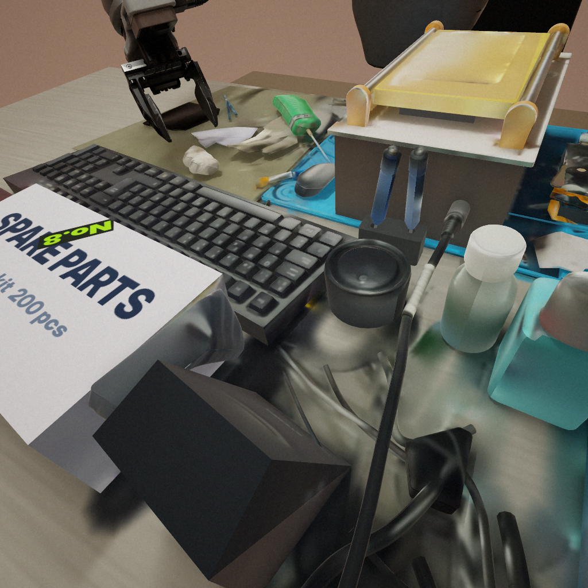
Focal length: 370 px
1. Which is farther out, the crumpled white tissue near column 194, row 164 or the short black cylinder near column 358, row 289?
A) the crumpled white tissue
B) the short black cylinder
A
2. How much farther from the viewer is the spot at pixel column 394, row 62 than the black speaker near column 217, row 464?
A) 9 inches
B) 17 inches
A
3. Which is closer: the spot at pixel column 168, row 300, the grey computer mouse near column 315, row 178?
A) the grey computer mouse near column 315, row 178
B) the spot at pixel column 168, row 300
B
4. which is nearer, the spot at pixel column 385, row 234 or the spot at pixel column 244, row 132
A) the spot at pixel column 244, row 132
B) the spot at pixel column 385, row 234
B
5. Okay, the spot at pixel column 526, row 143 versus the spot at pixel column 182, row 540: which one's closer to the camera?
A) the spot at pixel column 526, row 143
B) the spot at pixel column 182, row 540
B
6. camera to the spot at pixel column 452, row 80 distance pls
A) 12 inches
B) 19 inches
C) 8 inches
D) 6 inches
A
